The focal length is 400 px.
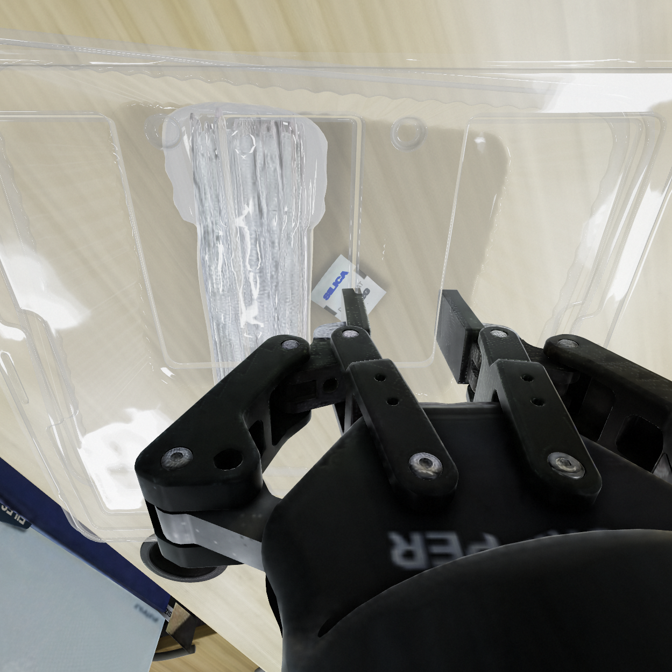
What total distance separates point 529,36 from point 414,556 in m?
0.272

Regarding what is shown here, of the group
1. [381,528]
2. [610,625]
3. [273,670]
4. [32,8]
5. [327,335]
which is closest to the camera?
[610,625]

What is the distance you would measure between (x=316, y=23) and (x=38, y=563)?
0.754 meters

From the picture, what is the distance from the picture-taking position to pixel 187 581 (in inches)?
17.94

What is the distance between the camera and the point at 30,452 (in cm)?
35.8

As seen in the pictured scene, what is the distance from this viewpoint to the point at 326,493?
0.074 metres

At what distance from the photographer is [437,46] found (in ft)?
0.734

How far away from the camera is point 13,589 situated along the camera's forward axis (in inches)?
21.57

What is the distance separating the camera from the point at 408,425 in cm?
8.1

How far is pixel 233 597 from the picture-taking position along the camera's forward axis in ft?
1.566

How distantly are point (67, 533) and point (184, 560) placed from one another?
72.6 cm

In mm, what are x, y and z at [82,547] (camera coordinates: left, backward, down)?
(406, -646, 341)

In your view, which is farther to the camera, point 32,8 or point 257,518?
point 32,8

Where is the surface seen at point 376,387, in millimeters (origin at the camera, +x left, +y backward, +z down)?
(-9, -91, 12)

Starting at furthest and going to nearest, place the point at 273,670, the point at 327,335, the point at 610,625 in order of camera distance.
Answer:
the point at 273,670, the point at 327,335, the point at 610,625

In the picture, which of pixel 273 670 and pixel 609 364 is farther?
pixel 273 670

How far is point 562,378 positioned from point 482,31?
0.207 metres

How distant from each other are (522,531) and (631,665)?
0.040m

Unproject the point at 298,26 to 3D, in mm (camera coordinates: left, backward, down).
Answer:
(20, -218, -166)

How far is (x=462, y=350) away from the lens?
0.443 feet

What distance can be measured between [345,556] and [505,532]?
27 mm

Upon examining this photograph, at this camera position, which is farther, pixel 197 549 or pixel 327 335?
pixel 327 335

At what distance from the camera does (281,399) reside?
121mm
